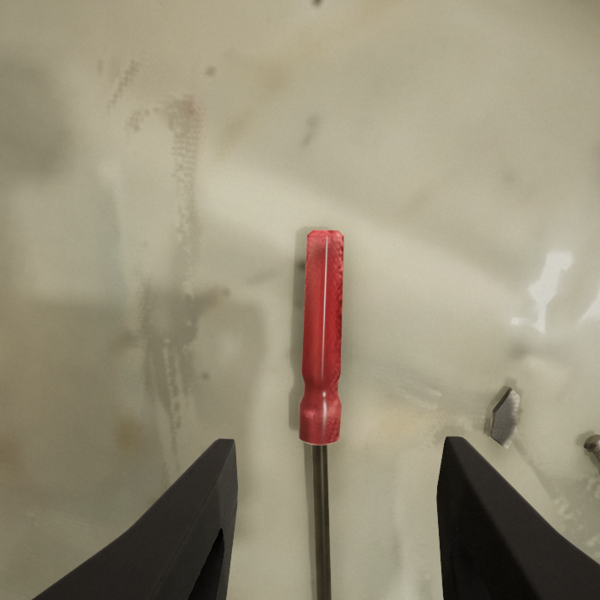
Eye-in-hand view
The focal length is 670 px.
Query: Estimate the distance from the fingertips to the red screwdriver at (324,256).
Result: The distance from the fingertips to the red screwdriver is 8.6cm.
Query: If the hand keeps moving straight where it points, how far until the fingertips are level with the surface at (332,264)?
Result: Along the gripper's pointing direction, the surface at (332,264) lies ahead of the fingertips by 8.6cm.
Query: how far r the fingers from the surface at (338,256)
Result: The surface at (338,256) sits 8.8cm from the gripper's fingertips.
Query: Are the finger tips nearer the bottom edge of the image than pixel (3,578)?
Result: No.
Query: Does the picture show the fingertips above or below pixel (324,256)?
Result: The fingertips appear below pixel (324,256) in the picture.
